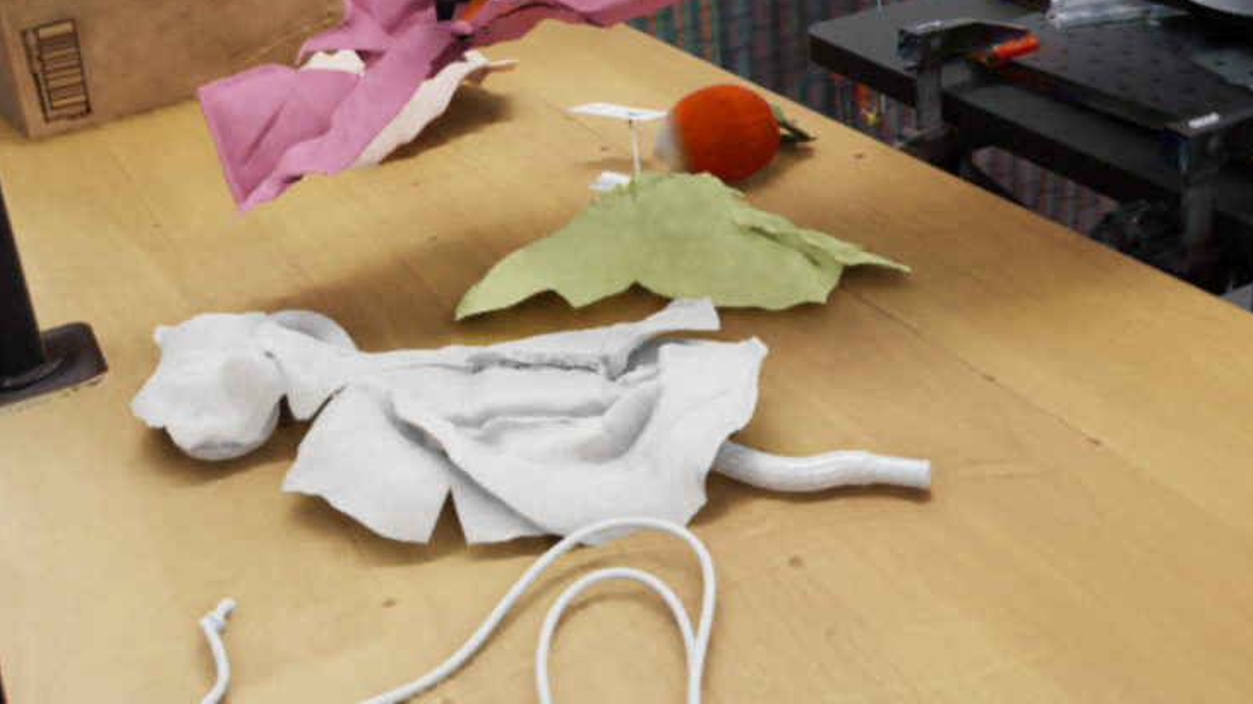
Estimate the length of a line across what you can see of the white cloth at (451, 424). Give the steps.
Physical size ≈ 26.4 cm
Opposite edges: (169, 434), (752, 415)
Apparent size = √((752 − 169)² + (434 − 415)²) = 583 px
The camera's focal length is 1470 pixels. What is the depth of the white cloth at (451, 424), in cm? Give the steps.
Depth = focal length × physical size / apparent size = 1470 × 26.4 / 583 = 66.6 cm
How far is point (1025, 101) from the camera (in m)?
0.943
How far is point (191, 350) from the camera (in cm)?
71.0
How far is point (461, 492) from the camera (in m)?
0.609
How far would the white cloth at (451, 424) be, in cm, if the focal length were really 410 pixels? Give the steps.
Depth = focal length × physical size / apparent size = 410 × 26.4 / 583 = 18.6 cm
